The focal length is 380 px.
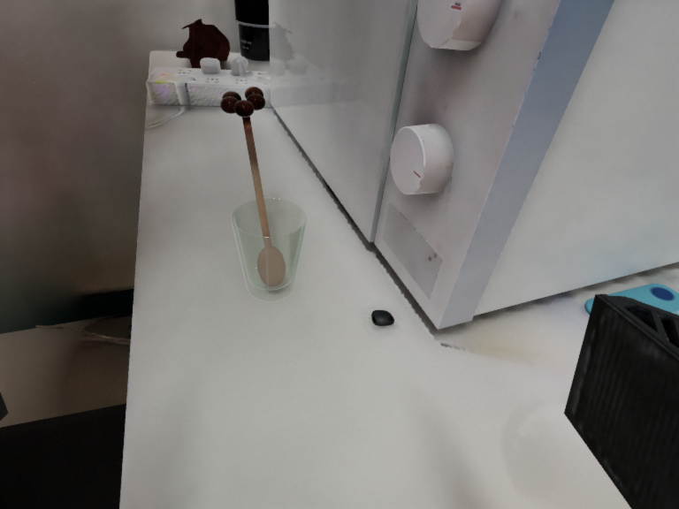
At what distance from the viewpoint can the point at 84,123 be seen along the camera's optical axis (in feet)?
2.808

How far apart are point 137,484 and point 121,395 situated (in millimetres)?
973

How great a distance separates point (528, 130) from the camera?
0.556ft

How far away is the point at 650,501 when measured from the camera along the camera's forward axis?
53mm

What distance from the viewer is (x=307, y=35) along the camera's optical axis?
376mm

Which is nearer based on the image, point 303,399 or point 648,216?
point 303,399

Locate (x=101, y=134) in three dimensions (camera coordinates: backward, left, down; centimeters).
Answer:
(-88.1, 54.8, -27.5)

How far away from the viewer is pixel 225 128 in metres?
0.515

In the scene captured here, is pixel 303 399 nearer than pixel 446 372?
Yes

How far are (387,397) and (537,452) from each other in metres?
0.083

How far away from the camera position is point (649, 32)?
16.5 centimetres

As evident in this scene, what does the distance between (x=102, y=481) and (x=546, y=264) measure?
0.714 m

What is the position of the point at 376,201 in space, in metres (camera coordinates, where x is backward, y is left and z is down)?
(-0.291, -0.028, -0.040)

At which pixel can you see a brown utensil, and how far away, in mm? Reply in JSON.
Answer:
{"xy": [253, 99], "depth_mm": 245}

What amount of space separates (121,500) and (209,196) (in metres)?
0.266

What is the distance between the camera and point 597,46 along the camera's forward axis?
160 millimetres

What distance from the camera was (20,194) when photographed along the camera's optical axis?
2.948ft

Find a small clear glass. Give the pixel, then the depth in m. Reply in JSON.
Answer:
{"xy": [263, 265], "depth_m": 0.243}

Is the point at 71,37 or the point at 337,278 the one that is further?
the point at 71,37
